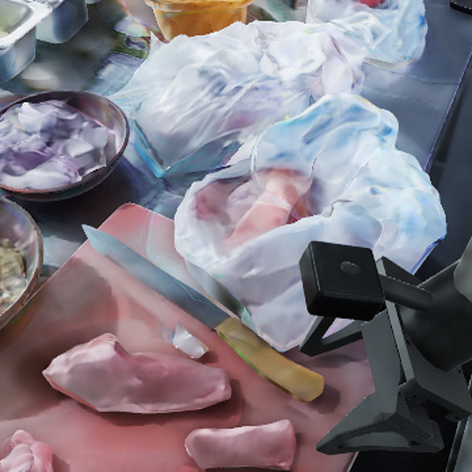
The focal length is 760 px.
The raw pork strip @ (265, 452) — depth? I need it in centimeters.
59.0 cm

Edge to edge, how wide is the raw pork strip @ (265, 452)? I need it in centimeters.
2.9 cm

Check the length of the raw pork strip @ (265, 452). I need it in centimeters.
8.7 cm

